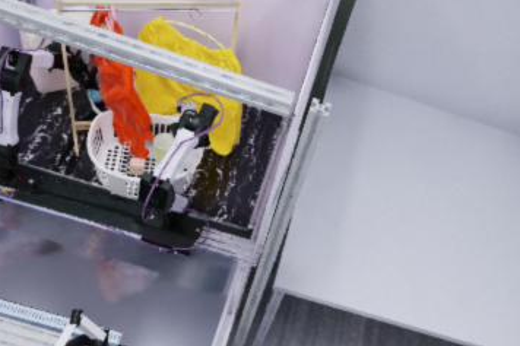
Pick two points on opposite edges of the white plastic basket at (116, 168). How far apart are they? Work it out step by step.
Physical size ≈ 32.9 cm
Endpoints: (95, 116), (129, 198)
Size in pixels = √((129 − 95)² + (198 − 116)²) = 89 px
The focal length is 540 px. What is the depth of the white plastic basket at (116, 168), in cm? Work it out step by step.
Distance = focal length × physical size / size in pixels = 540 × 32.9 / 89 = 199.6 cm
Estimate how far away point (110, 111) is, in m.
2.038
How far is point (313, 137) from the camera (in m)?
1.149
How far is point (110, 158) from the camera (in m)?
2.098
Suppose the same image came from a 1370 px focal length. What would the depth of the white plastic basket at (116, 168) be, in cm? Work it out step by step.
Distance = focal length × physical size / size in pixels = 1370 × 32.9 / 89 = 506.4 cm
